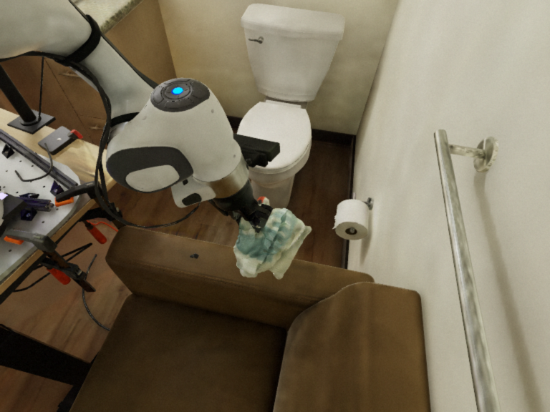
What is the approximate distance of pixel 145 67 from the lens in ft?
5.219

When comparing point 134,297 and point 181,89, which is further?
point 134,297

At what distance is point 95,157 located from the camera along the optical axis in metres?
0.835

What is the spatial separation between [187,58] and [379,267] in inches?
63.75

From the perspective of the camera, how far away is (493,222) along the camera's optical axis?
414mm

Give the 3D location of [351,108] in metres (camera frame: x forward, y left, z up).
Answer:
(1.882, -0.467, 0.593)

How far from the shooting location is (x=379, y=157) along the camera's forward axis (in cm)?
118.9

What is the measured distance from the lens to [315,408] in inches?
22.00

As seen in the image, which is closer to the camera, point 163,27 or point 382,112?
point 382,112

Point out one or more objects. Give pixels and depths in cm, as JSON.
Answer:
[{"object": "toilet paper roll", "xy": [351, 213], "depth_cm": 110.1}]

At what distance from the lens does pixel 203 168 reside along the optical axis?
446mm

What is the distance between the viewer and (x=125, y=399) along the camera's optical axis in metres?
0.800

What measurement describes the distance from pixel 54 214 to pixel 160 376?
49.5cm

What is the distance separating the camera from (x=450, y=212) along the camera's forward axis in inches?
15.21

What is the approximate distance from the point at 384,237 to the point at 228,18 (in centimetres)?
138.8

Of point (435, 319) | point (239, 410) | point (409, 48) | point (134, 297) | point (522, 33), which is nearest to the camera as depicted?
point (522, 33)

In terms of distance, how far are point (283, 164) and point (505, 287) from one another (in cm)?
104.1

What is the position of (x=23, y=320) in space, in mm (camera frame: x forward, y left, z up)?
(1364, 1106, -502)
